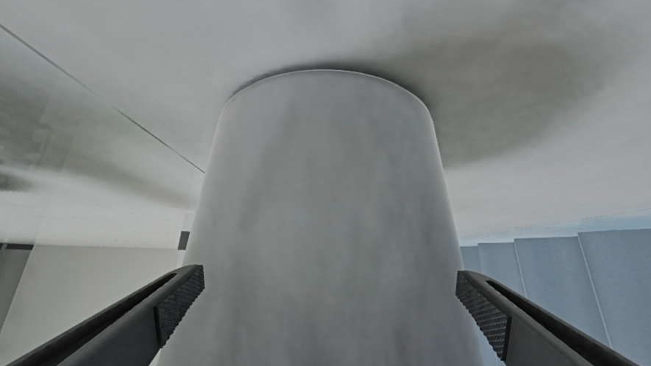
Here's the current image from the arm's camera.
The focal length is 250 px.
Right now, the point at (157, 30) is 15.0 cm from the gripper tips.
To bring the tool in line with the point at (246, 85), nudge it left.
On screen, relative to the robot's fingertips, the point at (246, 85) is higher.
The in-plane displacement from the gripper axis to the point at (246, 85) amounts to 5.6 cm left and 8.5 cm up.
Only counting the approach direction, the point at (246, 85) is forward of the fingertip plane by 9.3 cm.
